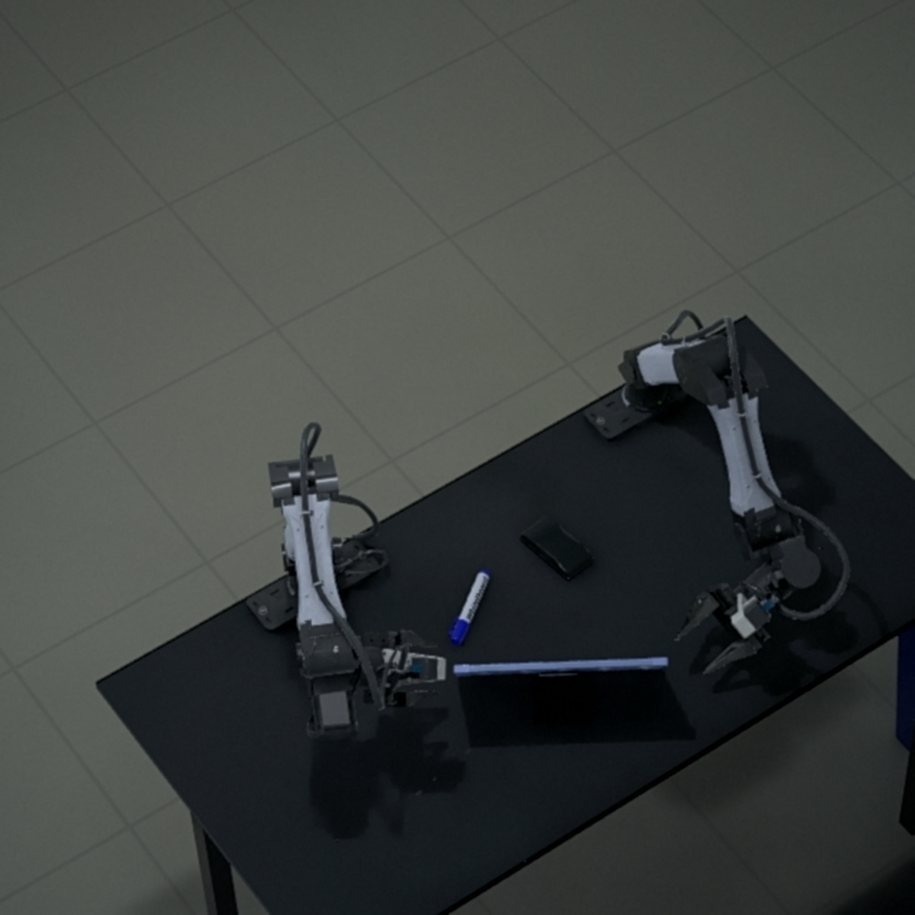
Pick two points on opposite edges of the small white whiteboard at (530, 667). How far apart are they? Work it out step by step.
Real size ≈ 29.8 cm
Endpoints: (453, 670), (667, 663)
Apparent size = sqrt((667 - 453)^2 + (670 - 663)^2) = 214 px
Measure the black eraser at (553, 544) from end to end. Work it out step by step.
Real size ≈ 10.6 cm
Endpoints: (531, 526), (583, 570)
Apparent size = sqrt((583 - 531)^2 + (570 - 526)^2) = 68 px
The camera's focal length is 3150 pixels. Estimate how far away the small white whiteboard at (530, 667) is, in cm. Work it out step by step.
Depth = focal length * real size / apparent size = 3150 * 29.8 / 214 = 438.6 cm
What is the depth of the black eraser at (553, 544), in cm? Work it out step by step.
Depth = focal length * real size / apparent size = 3150 * 10.6 / 68 = 491.0 cm
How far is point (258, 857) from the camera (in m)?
4.408
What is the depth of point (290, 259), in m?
6.122
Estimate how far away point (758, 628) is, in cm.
443.8
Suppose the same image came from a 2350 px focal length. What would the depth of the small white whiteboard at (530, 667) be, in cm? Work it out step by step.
Depth = focal length * real size / apparent size = 2350 * 29.8 / 214 = 327.2 cm
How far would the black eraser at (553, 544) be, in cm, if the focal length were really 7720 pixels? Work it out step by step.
Depth = focal length * real size / apparent size = 7720 * 10.6 / 68 = 1203.4 cm
